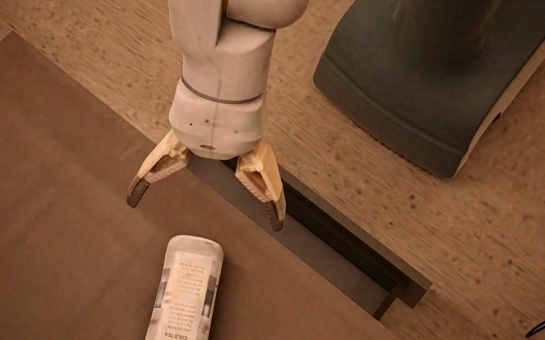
3D dist the plastic bottle near (x=190, y=304) to point (x=88, y=156) - 23.5 cm
closest between point (x=88, y=156) and point (x=419, y=100) - point (x=88, y=156)
line length point (x=48, y=147) to point (x=86, y=110) - 6.4 cm
the plastic bottle near (x=190, y=304) range from camera - 94.7 cm
camera-to-point (x=394, y=107) distance - 186.0 cm
range to point (x=270, y=260) - 103.3 cm
depth at point (x=86, y=110) - 108.9 cm
